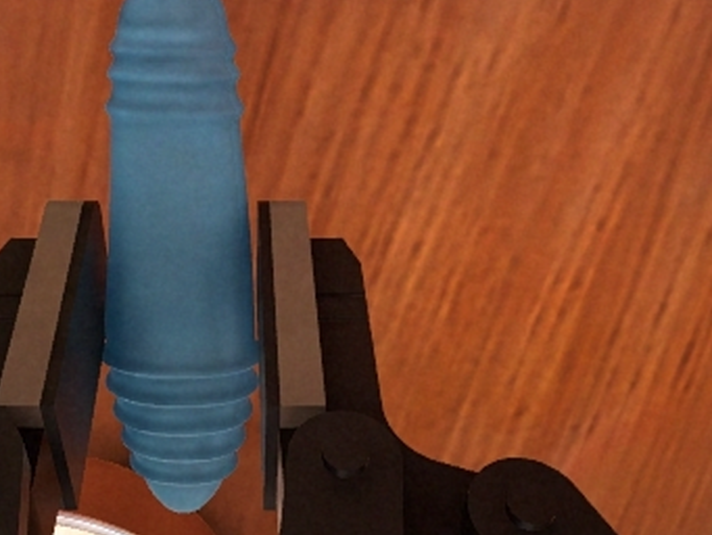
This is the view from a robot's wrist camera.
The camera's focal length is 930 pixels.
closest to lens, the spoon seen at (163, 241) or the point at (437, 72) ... spoon seen at (163, 241)
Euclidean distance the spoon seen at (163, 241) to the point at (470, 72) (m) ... 0.084
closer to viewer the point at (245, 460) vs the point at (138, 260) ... point at (138, 260)
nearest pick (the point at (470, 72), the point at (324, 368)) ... point at (324, 368)
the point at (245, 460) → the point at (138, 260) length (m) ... 0.099
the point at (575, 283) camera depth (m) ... 0.202
